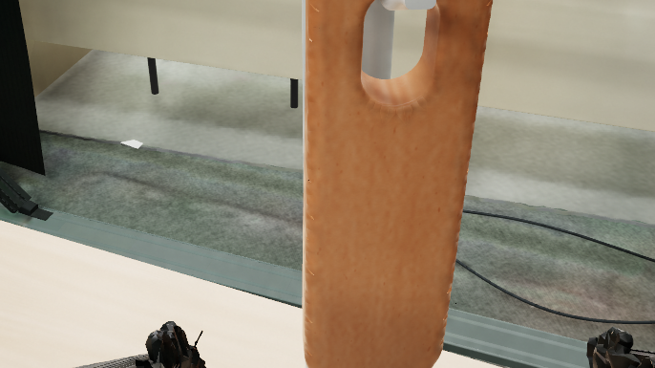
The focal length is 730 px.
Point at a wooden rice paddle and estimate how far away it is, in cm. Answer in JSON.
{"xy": [376, 360], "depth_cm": 13.5}
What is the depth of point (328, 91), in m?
0.102
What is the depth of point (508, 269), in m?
1.458
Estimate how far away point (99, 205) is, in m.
1.627
